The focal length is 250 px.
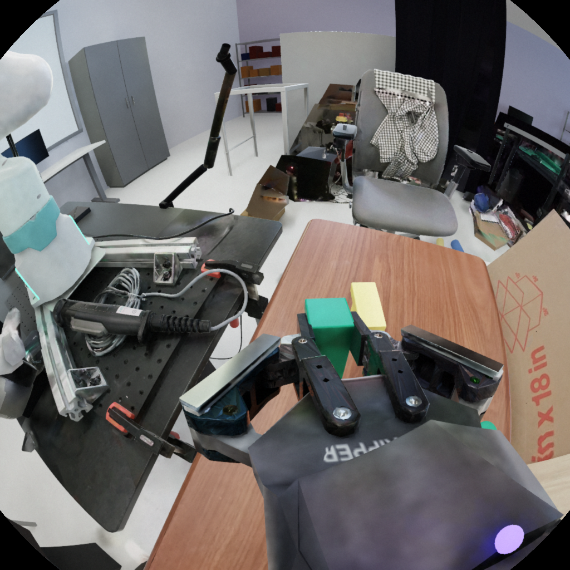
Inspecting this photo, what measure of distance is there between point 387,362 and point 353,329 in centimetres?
5.4

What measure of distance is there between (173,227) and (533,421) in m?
0.73

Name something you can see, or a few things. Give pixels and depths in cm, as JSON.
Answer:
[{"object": "carton", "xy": [273, 204], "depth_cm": 149.4}, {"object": "grey chair", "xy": [397, 104], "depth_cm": 89.6}]

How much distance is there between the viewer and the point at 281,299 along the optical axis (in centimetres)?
32.3

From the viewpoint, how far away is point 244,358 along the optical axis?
0.335 feet

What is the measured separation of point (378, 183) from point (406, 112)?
0.40 m

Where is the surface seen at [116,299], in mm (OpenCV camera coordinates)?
(-294, 25, 367)

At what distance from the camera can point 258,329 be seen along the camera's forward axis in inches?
11.65

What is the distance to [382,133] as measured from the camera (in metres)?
0.98

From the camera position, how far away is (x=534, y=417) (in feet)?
0.56

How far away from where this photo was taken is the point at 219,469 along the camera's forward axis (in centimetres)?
18.8

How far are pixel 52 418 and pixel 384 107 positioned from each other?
1.51 m

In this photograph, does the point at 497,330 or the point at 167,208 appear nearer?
the point at 497,330

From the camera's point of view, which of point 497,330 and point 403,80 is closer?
point 497,330

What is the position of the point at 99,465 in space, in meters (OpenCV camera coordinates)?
(-0.238, 0.232, 0.198)

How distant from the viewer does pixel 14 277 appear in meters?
0.45

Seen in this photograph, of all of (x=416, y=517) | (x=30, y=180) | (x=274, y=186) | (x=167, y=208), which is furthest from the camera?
(x=274, y=186)

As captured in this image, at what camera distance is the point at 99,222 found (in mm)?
574
